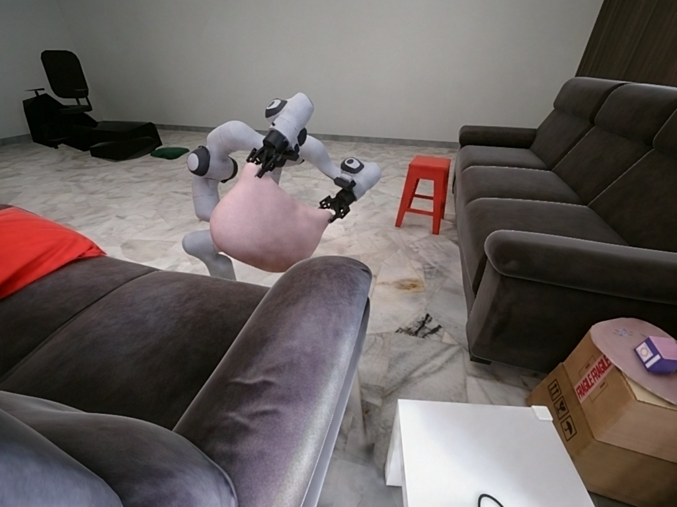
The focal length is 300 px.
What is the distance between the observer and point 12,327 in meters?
0.743

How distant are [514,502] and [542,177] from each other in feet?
5.629

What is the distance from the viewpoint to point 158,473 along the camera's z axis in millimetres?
277

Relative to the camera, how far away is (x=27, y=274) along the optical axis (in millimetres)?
859

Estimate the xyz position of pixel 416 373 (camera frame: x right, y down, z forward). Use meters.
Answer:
(0.307, 0.473, 1.159)

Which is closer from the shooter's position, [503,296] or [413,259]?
[503,296]

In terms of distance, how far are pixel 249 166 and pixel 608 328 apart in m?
1.107

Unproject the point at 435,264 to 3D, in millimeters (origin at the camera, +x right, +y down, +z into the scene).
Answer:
(584, 66, 1781)

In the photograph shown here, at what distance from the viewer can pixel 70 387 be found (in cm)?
61.9

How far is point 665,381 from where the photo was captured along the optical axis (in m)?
0.644

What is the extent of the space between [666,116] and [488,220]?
2.579ft

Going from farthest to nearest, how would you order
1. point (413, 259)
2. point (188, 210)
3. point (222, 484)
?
point (188, 210), point (413, 259), point (222, 484)

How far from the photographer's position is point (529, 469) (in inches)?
23.08

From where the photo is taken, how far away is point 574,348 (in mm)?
902

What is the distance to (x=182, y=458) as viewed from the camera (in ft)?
1.094

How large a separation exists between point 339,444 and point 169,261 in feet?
4.762

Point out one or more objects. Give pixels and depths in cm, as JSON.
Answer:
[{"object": "red stool", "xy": [433, 169], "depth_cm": 189.9}, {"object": "pink pillow", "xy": [271, 238], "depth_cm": 100.9}]

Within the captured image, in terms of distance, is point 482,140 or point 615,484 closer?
point 615,484
